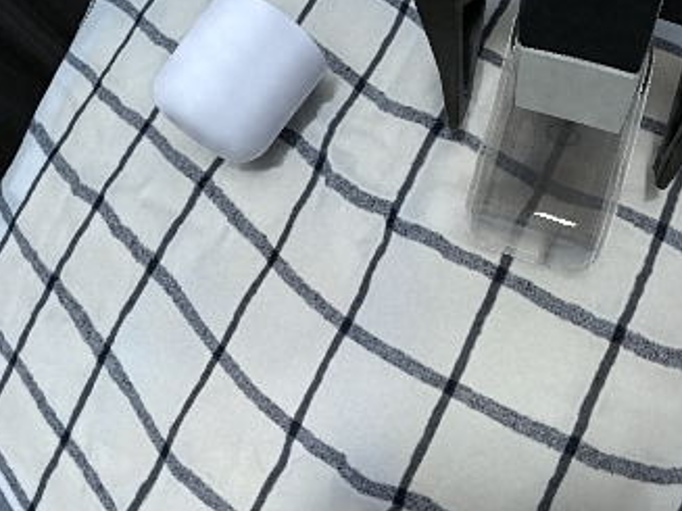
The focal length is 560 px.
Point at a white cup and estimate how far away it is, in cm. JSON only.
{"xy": [215, 80], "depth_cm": 23.2}
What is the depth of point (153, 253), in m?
0.29
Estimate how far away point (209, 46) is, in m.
0.23
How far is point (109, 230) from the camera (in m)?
0.30
